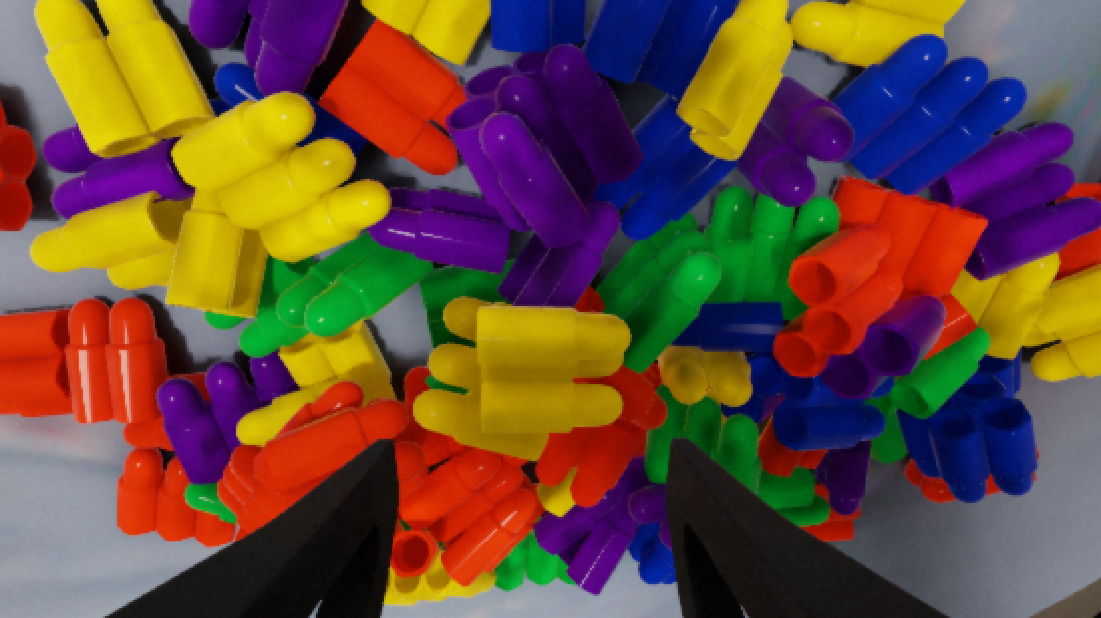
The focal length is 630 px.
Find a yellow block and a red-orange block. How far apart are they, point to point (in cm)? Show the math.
Yellow block: pixel (537, 374), depth ≈ 16.8 cm
Red-orange block: pixel (412, 90), depth ≈ 16.1 cm
Difference in the image plane ≈ 8.0 cm
Depth difference = 16.8 - 16.1 = 0.7 cm
Distance = sqrt(difference in the image plane^2 + depth difference^2) = sqrt(8.0^2 + 0.7^2) = 8.0 cm
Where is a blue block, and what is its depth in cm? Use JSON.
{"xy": [533, 18], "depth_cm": 14.6}
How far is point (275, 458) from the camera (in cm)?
17.0
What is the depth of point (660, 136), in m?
0.173
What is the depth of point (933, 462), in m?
0.220
